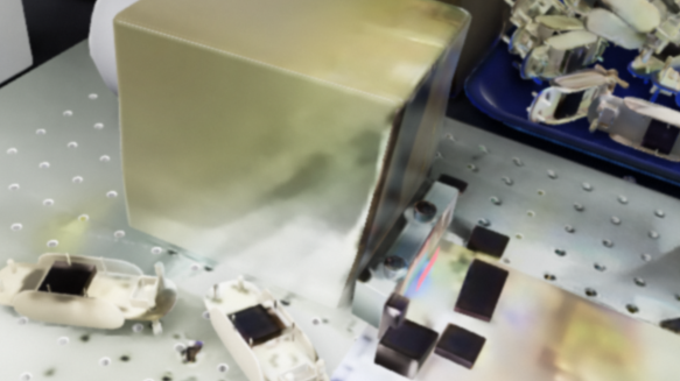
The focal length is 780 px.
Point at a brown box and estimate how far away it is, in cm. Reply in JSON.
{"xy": [261, 139], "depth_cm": 36.4}
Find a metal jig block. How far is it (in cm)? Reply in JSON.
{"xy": [421, 233], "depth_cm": 42.4}
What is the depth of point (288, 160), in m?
0.364
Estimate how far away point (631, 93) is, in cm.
62.7
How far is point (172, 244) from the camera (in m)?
0.433
